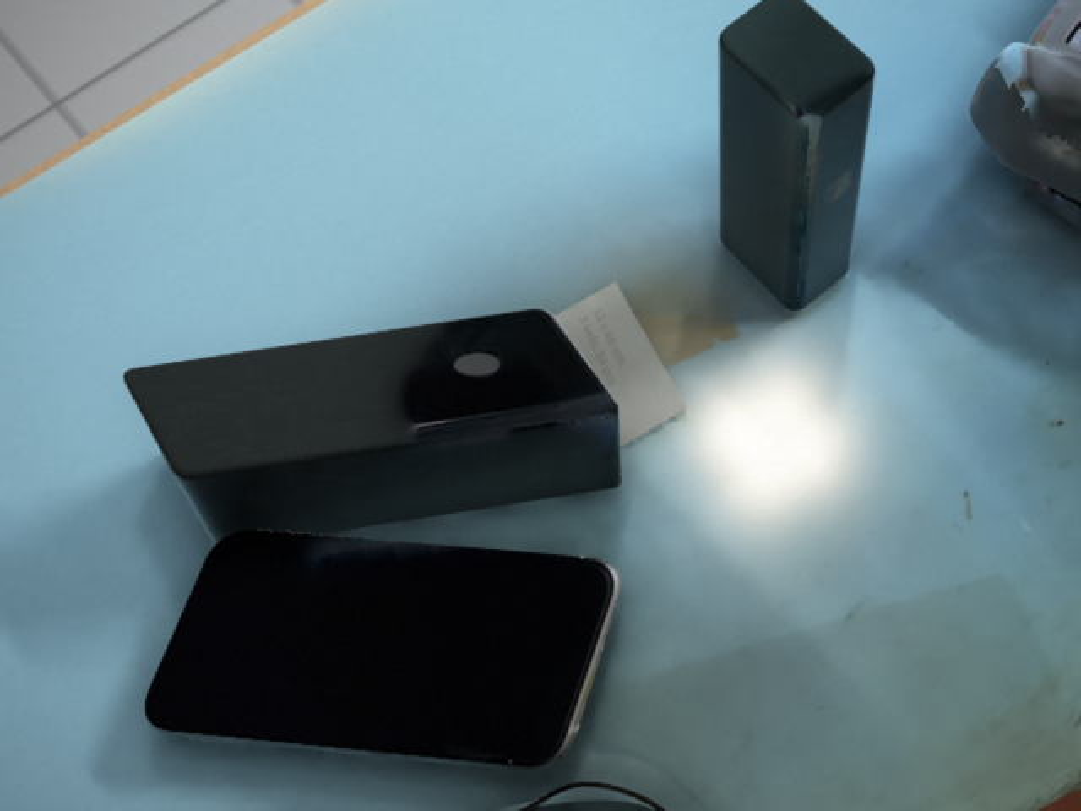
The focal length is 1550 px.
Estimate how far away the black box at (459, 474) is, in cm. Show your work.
Physical size ≈ 15.3 cm
Edges: (194, 510), (619, 454)
Apparent size = √((619 − 194)² + (510 − 454)²) = 429 px
Distance = focal length × physical size / apparent size = 1550 × 15.3 / 429 = 55.3 cm
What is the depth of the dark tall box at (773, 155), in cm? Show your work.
Physical size ≈ 5.5 cm
Edges: (719, 155), (864, 155)
Apparent size = 864 − 719 = 145 px
Distance = focal length × physical size / apparent size = 1550 × 5.5 / 145 = 58.8 cm
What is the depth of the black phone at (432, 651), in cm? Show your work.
Physical size ≈ 14.9 cm
Edges: (175, 625), (595, 668)
Apparent size = √((595 − 175)² + (668 − 625)²) = 422 px
Distance = focal length × physical size / apparent size = 1550 × 14.9 / 422 = 54.7 cm
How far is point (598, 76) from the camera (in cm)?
67.4
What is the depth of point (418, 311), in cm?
62.6
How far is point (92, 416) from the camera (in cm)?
61.6
